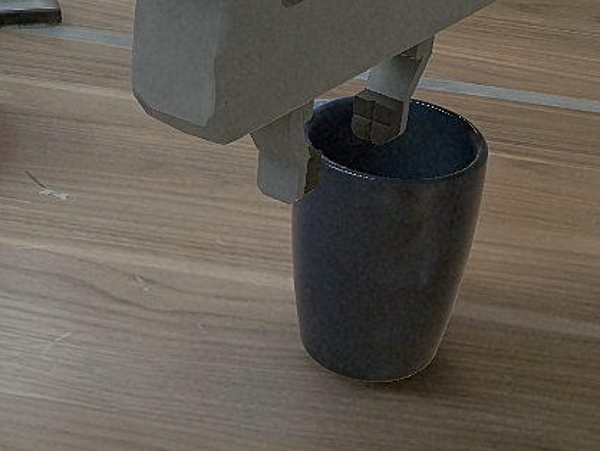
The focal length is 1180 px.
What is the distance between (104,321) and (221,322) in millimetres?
53

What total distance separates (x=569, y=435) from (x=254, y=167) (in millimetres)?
261

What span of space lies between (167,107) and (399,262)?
0.150m

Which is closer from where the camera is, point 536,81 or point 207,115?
point 207,115

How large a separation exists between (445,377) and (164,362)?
0.409 feet

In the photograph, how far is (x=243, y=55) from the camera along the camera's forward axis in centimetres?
34.6

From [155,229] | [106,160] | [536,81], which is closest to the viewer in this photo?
[155,229]

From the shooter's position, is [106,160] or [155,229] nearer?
[155,229]

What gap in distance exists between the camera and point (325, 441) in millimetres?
487

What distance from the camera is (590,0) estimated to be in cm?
96.4

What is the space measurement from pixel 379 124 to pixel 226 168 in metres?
0.218

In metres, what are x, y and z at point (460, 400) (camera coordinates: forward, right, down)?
(0.514, 0.070, 0.076)

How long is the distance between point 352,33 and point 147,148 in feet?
1.029

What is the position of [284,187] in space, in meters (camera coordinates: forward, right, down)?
(0.425, -0.005, -0.014)

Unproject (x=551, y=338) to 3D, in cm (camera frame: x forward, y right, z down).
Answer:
(55.8, 12.0, 5.4)

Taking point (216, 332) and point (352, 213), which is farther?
point (216, 332)

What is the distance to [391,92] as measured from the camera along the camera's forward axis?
47.2cm

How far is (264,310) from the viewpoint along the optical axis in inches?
22.12

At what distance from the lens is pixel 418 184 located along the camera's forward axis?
1.496 feet

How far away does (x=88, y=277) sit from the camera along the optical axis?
1.889 ft

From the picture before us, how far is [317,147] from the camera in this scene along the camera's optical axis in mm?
514

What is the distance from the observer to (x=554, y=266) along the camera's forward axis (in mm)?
612

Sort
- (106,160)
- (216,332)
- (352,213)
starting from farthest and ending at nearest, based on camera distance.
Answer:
(106,160)
(216,332)
(352,213)
